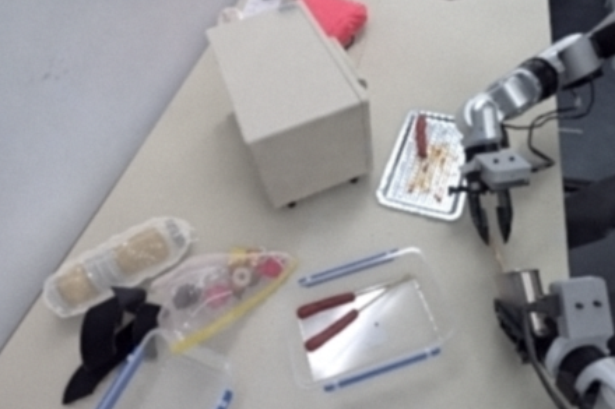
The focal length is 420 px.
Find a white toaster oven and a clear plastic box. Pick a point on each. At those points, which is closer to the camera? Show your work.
White toaster oven: at (297, 67), depth ≈ 62.5 cm
Clear plastic box: at (403, 316), depth ≈ 56.7 cm
Depths: 56.7 < 62.5
Closer to the camera: clear plastic box
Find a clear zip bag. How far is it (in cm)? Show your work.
Position in the image: (228, 284)
Opposite edges: (158, 317), (287, 254)
Size in the image = √((287 − 158)² + (317 − 254)²) = 144 px
Real size ≈ 18.4 cm
Depth = focal length × real size / size in the image = 420 × 18.4 / 144 = 53.7 cm
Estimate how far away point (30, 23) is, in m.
0.600
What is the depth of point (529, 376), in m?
0.510
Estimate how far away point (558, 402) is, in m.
0.377
